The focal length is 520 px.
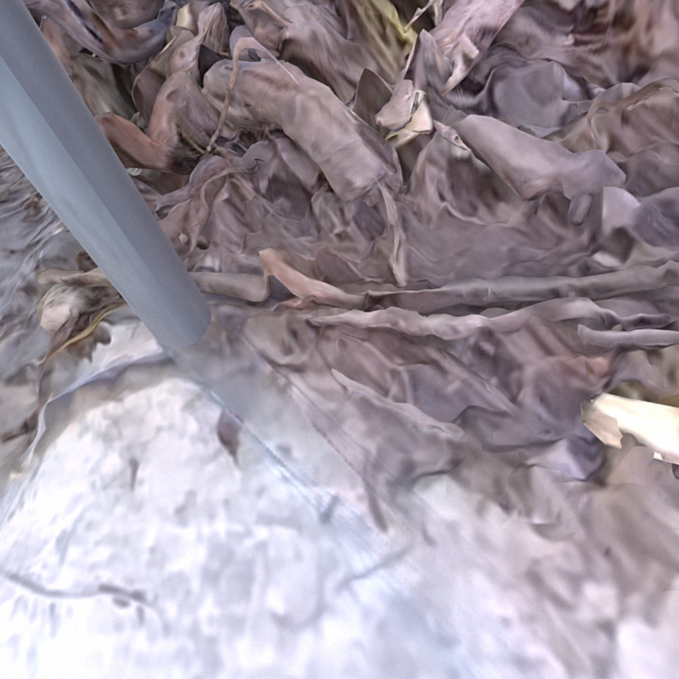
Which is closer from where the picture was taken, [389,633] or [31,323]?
[389,633]

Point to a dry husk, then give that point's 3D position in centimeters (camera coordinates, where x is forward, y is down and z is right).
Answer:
(611, 414), at (27.3, 3.9, 14.1)

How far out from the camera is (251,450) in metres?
0.330

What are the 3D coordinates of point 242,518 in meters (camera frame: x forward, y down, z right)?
(0.309, 0.105, -0.057)

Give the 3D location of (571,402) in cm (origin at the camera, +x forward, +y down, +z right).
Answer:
(30.4, 3.6, 13.4)

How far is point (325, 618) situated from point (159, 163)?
394 millimetres

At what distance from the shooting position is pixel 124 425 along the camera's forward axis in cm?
35.4

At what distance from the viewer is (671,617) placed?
0.237 meters

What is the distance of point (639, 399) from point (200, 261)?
321 millimetres

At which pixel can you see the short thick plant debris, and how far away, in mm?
(315, 113), 404 mm

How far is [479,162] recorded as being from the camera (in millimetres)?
397

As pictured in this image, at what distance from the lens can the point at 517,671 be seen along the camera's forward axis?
238mm

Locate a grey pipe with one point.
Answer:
(172, 301)

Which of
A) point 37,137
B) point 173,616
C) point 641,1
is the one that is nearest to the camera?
point 37,137

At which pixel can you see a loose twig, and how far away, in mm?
[445,297], 351 mm

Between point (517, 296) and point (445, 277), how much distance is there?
5.9 centimetres

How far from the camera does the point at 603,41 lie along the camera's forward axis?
0.436 m

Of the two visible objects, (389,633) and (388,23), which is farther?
(388,23)

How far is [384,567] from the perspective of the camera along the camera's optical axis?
0.275 meters

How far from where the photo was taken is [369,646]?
0.842ft

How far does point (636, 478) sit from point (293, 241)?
11.32 inches
